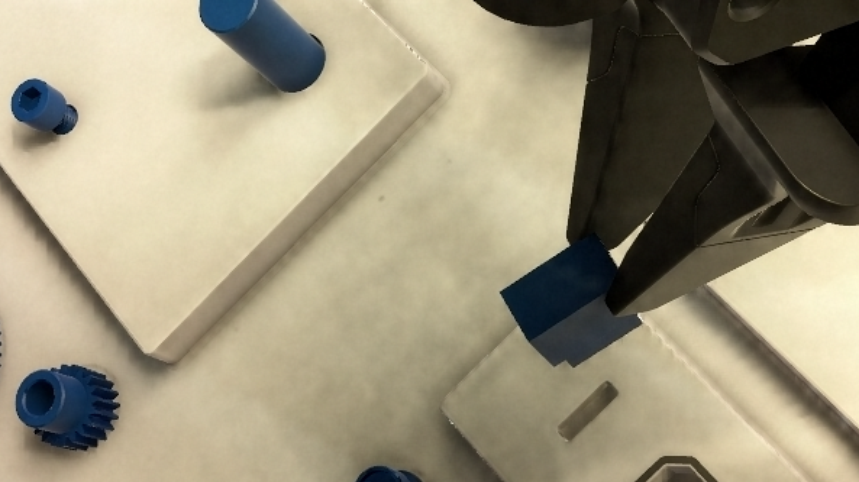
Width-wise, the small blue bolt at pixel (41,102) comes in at 12 mm.
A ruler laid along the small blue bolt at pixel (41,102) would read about 19 mm.
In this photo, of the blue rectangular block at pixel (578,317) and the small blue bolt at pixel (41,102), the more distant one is the small blue bolt.
